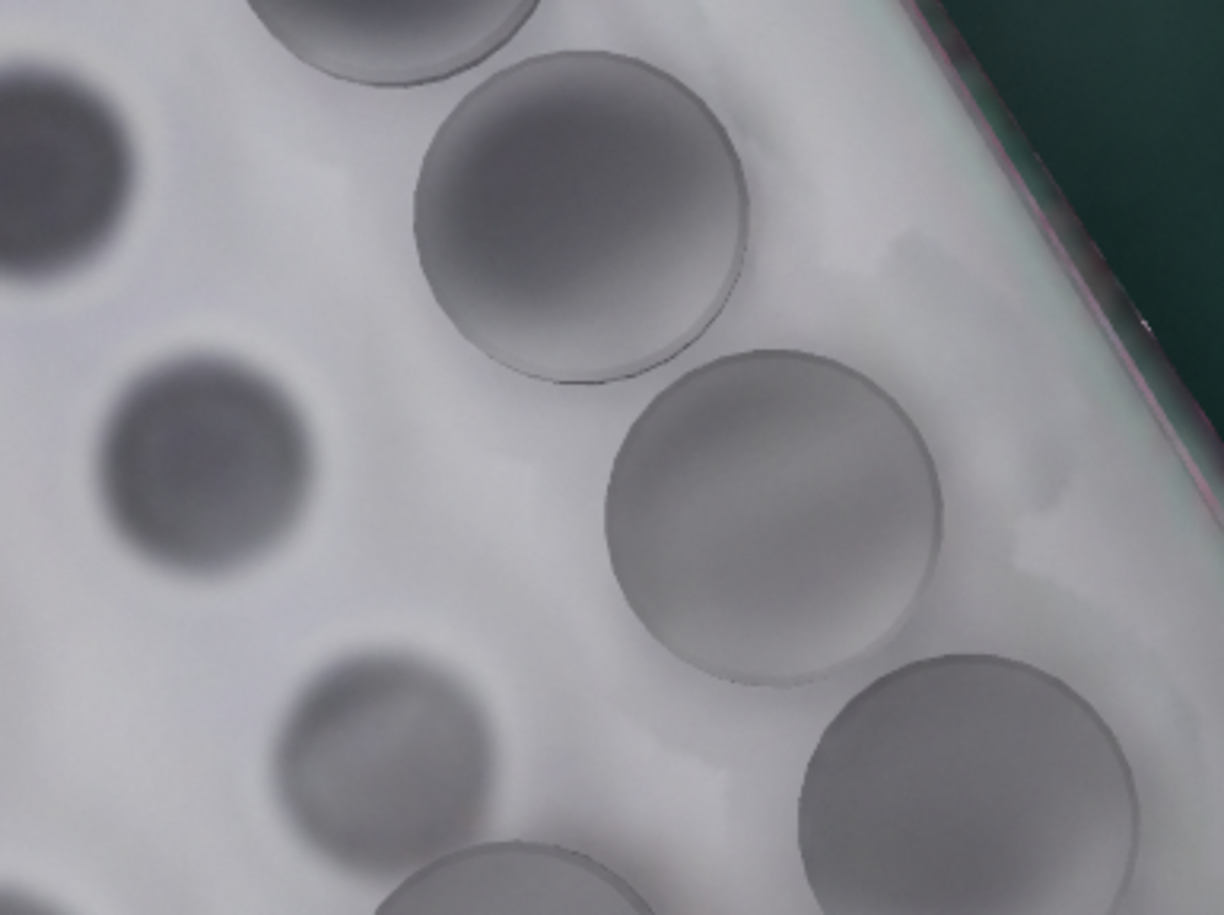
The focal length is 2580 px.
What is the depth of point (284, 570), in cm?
15.4
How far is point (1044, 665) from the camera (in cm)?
15.3
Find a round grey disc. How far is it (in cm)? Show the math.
Location: (631, 173)
Edge pixels: (413, 217), (749, 217)
Size in the image = 749 - 413 = 336 px
True size ≈ 2.0 cm
Distance from the camera = focal length * true size / size in the image = 2580 * 2.0 / 336 = 15.4 cm
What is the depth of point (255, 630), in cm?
15.4
